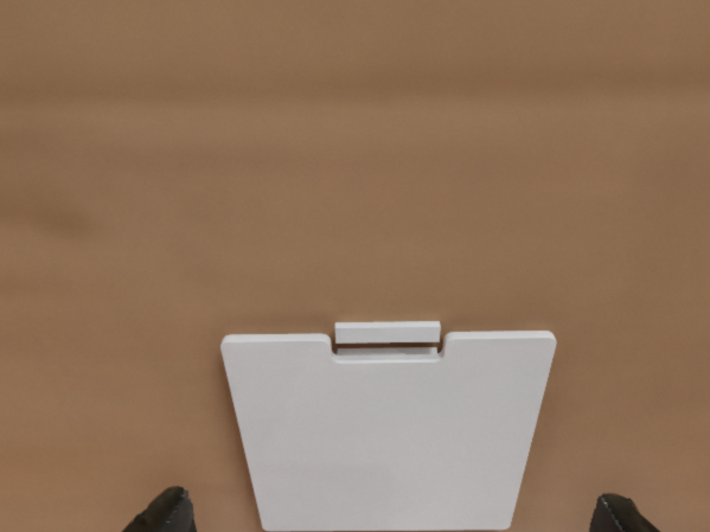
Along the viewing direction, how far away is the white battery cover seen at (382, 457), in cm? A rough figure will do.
11 cm, roughly.
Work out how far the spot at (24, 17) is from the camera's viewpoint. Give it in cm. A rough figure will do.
6 cm.
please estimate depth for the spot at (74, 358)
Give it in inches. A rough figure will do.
I'd estimate 4 in.
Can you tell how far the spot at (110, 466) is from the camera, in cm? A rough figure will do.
11 cm or so.
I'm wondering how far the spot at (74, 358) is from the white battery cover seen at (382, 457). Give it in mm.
Roughly 63 mm in a straight line.
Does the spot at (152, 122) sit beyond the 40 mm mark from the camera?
Yes.
